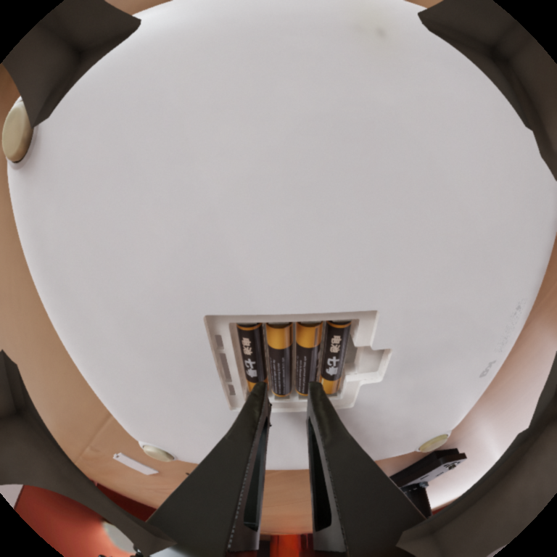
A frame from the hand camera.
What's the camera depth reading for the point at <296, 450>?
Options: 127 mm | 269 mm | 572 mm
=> 127 mm
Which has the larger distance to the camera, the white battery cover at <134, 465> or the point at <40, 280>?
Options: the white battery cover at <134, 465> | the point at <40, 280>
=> the white battery cover at <134, 465>
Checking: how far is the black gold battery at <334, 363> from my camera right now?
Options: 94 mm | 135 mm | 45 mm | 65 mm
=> 94 mm
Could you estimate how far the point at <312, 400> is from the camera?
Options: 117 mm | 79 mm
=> 79 mm
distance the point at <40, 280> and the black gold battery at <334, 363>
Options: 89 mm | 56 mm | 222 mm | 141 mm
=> 141 mm
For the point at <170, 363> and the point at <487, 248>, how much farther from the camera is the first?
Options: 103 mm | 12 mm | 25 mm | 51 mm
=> 25 mm
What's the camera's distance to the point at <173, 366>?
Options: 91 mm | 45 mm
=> 91 mm
